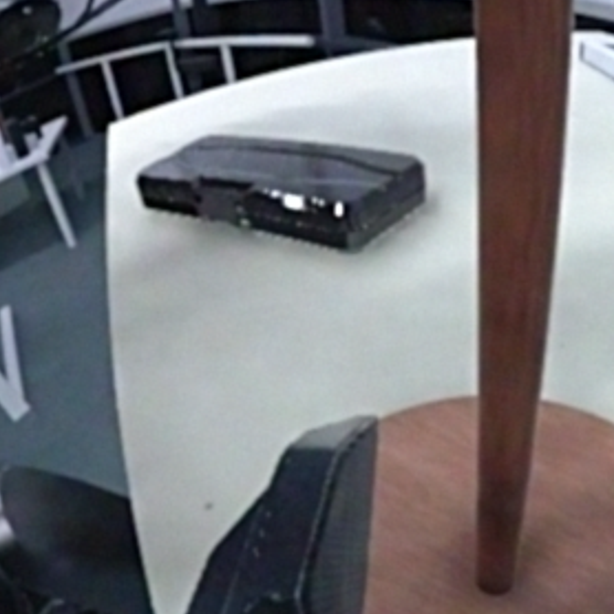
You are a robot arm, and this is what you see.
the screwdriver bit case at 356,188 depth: 30.1 centimeters
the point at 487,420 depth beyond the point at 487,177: 2.4 centimeters
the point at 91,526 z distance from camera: 36.6 centimeters
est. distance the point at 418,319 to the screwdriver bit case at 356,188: 8.8 centimeters
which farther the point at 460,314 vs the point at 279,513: The point at 460,314
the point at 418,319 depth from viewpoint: 25.1 centimeters
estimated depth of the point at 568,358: 21.3 centimeters
